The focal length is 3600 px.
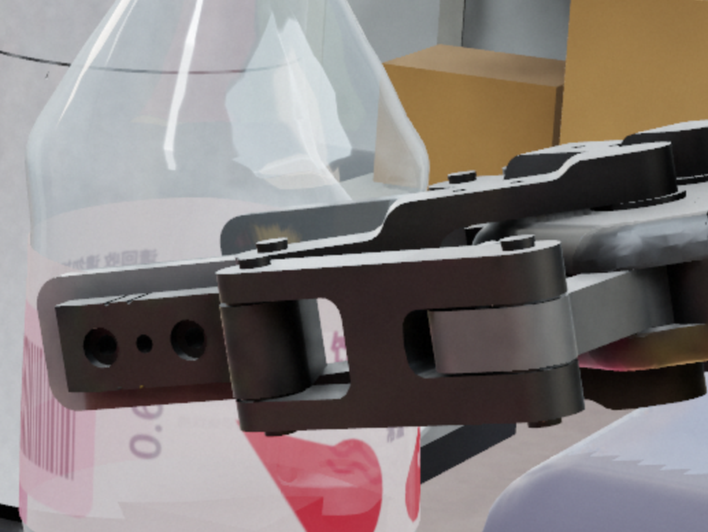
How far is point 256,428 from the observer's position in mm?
537

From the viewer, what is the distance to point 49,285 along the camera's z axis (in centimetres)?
57.8

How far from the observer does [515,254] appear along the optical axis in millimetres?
505

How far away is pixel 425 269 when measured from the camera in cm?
51.3

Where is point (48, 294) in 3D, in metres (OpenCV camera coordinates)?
(-0.049, 0.005, 0.578)

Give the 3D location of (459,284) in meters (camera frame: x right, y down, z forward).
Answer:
(0.015, 0.003, 0.510)

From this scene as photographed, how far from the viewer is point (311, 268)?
525 mm

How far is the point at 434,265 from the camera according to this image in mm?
512

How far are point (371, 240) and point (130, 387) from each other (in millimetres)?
47

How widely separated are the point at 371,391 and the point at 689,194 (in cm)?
6.6

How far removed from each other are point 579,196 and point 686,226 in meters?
0.026

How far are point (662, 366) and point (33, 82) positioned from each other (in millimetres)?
613

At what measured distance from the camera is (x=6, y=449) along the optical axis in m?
1.136

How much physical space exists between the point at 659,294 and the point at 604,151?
0.112ft

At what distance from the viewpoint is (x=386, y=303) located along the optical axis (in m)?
0.518

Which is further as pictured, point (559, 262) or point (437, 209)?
point (437, 209)

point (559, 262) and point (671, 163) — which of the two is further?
point (671, 163)

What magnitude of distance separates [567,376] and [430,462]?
2.355ft

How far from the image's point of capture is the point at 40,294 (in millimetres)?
579

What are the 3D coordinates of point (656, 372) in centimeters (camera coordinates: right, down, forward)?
(4.6, 1.6, 55.1)
